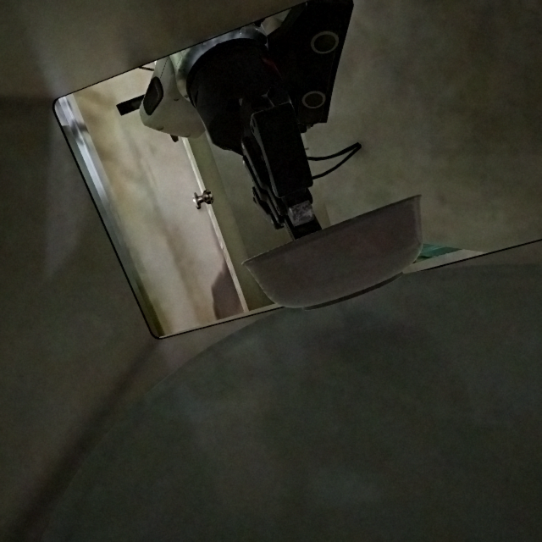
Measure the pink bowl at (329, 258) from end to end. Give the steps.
Real size ≈ 9.5 cm
Edges: (264, 292), (422, 231)
Size in the image = √((422 − 264)² + (292 − 231)²) = 169 px
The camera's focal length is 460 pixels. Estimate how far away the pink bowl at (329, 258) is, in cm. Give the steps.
Distance = focal length × real size ÷ size in the image = 460 × 9.5 ÷ 169 = 25.9 cm
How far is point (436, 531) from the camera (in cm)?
14.7
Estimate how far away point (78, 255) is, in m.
0.332
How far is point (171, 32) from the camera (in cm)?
27.6
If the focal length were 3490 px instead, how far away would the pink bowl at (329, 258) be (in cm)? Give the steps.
Distance = focal length × real size ÷ size in the image = 3490 × 9.5 ÷ 169 = 196.2 cm
